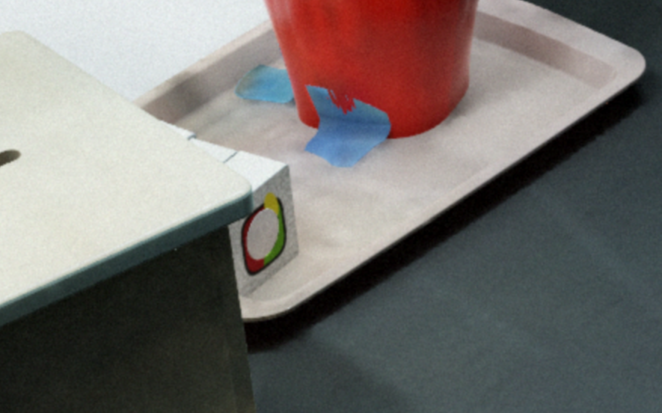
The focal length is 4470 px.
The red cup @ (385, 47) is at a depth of 1.62 metres.
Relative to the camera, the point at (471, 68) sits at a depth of 1.69 metres.
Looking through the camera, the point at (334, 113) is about 1.65 metres away.
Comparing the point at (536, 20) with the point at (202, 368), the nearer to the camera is the point at (202, 368).
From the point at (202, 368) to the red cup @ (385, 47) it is 0.22 metres.
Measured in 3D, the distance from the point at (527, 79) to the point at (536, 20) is 0.03 metres.
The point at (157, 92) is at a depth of 1.68 metres.
